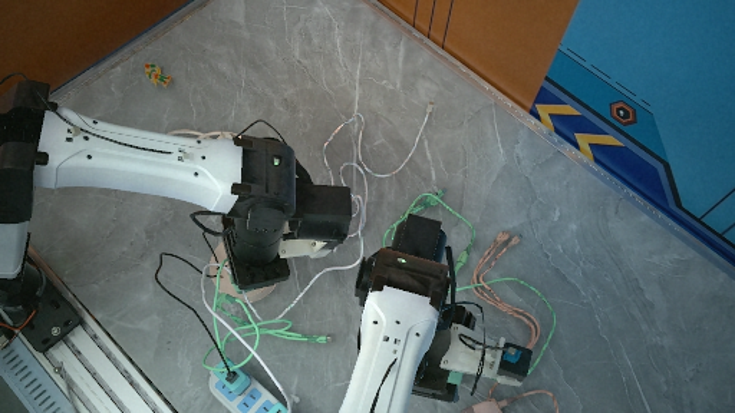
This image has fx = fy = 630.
The green charging cable located at (434,201) has a depth from the camera of 0.985 m.
Along the camera's viewing axis, the orange charging cable located at (531,344) is 0.878 m out.
The camera's distance to the surface at (388,195) comes out to 0.997 m.
Between the surface at (102,98) and the surface at (595,20), the one more in the foreground is the surface at (595,20).
The surface at (630,48) appears at a camera distance of 0.861 m.
The surface at (259,158) has a depth from the camera of 0.631 m.
Measured in 3D, the distance from the surface at (418,205) to the surface at (630,48) is 0.377 m.
